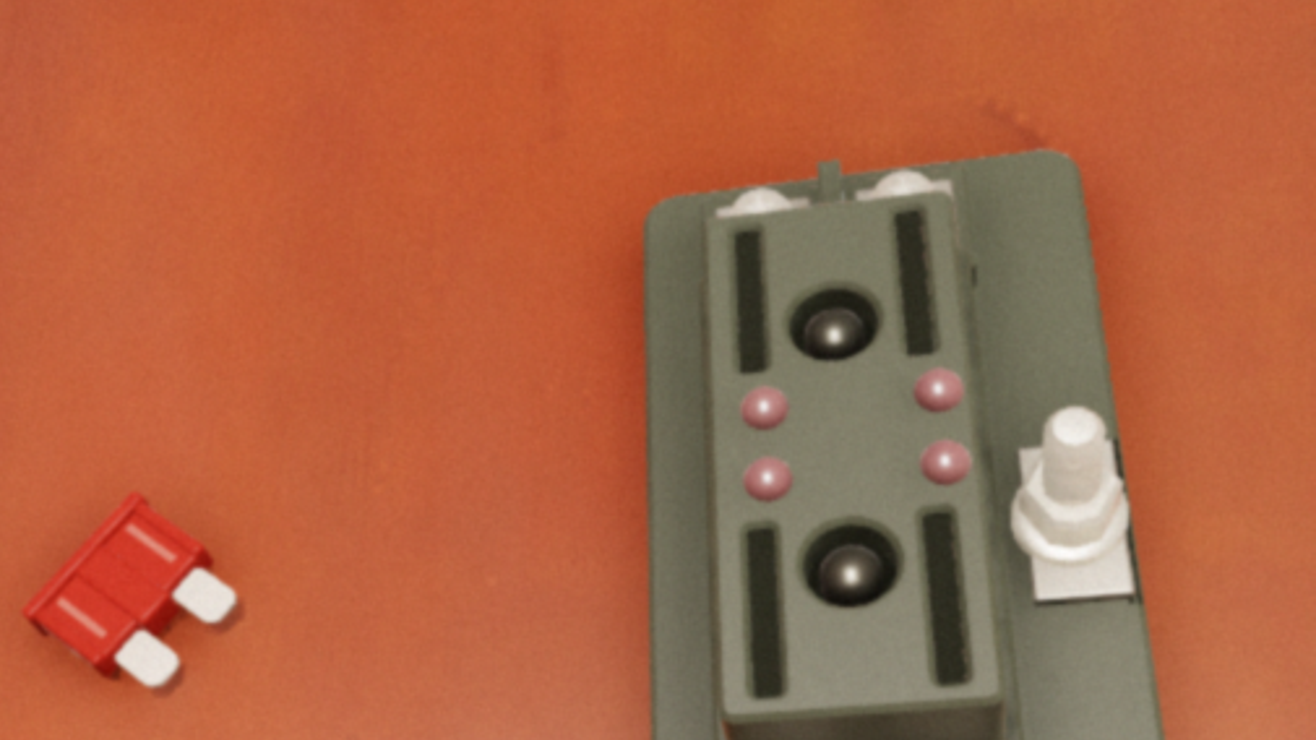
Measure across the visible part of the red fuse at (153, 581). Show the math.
True size ≈ 1.8 cm
Opposite edges: (81, 658), (193, 539)
Apparent size = √((193 - 81)² + (658 - 539)²) = 163 px
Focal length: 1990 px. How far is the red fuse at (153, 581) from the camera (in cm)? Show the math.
Depth = focal length · true size / apparent size = 1990 · 1.8 / 163 = 22.0 cm
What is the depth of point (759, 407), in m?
0.189
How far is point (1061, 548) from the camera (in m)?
0.195
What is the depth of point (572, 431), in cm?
22.7
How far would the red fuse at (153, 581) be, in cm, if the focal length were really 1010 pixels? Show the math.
Depth = focal length · true size / apparent size = 1010 · 1.8 / 163 = 11.2 cm
